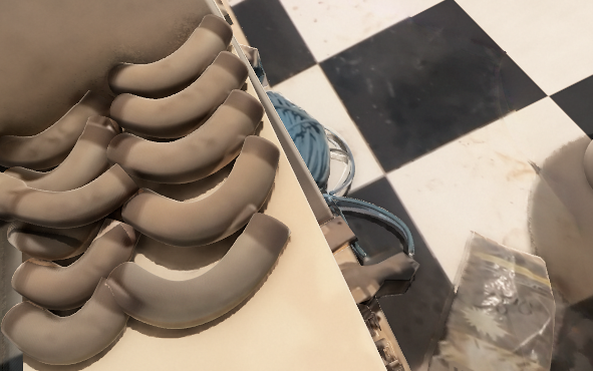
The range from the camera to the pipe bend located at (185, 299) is 0.334 meters.
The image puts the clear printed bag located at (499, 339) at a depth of 0.769 meters.
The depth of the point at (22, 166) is 0.472 meters.
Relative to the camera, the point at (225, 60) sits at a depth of 0.425 meters.
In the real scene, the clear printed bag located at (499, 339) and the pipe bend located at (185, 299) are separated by 0.645 meters, point to point.
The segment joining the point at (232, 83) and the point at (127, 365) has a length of 0.263 meters.
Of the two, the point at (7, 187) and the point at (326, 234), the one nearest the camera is the point at (7, 187).
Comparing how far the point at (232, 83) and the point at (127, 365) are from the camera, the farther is the point at (232, 83).
